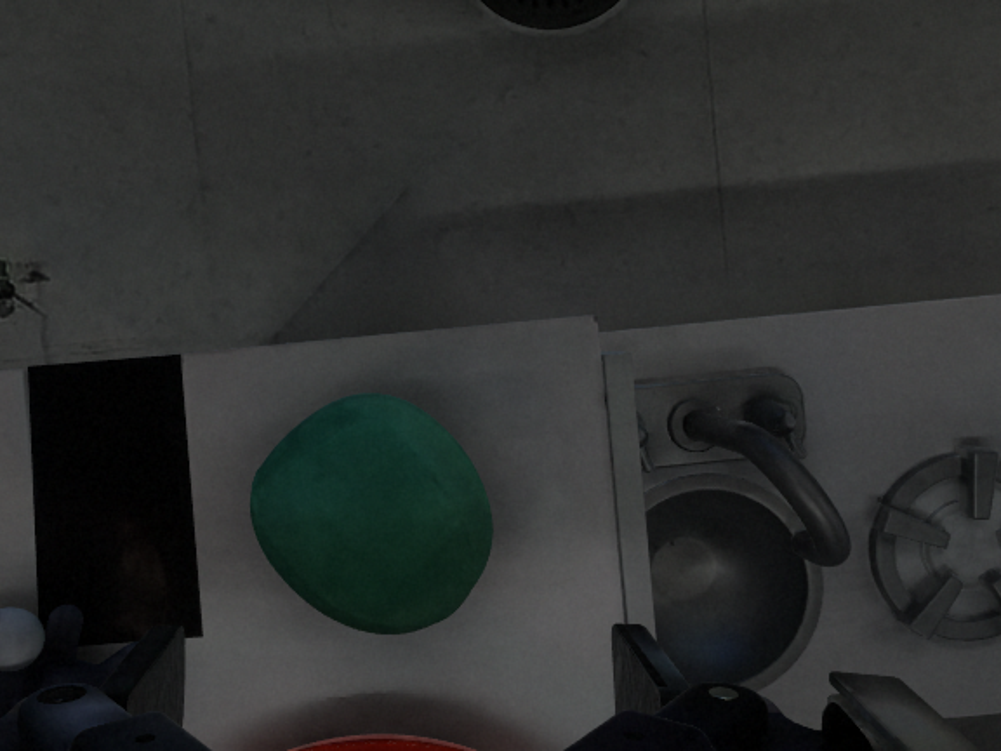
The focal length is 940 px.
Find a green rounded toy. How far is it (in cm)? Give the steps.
Pixel: (360, 463)
Opposite edges: (291, 431), (462, 603)
Apparent span = sqrt((462 - 291)**2 + (603 - 431)**2) = 243 px
Real span ~ 6.5 cm
Depth = focal length * real span / apparent span = 940 * 6.5 / 243 = 25.1 cm
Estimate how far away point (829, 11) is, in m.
1.09
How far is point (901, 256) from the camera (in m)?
1.10
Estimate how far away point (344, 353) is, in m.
0.29
